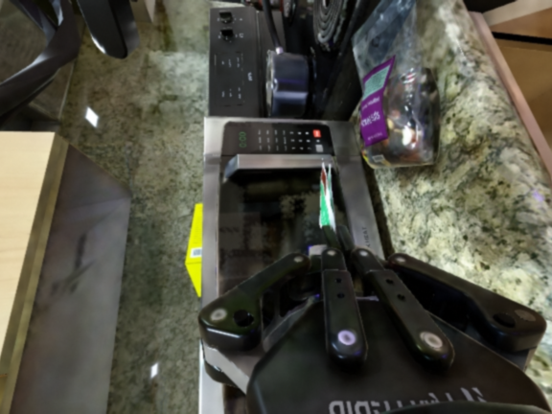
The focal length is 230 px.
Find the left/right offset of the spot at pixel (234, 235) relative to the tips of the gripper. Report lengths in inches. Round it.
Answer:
Left by 4 inches.
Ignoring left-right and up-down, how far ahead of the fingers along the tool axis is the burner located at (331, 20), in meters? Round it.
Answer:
0.33 meters.
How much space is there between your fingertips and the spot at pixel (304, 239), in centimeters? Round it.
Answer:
17 centimeters.
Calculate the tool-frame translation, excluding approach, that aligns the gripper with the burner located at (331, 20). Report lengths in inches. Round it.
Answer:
Right by 1 inch, up by 10 inches.
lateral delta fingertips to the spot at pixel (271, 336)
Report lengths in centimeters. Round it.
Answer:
Left by 6 centimeters.
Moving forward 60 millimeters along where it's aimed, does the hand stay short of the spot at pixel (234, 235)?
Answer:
Yes.
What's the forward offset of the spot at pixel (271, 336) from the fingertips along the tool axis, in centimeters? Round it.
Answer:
6 centimeters.
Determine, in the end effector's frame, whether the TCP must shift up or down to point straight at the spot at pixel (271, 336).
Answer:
It's down.
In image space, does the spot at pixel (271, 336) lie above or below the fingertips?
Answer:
The spot at pixel (271, 336) appears below the fingertips in the photo.
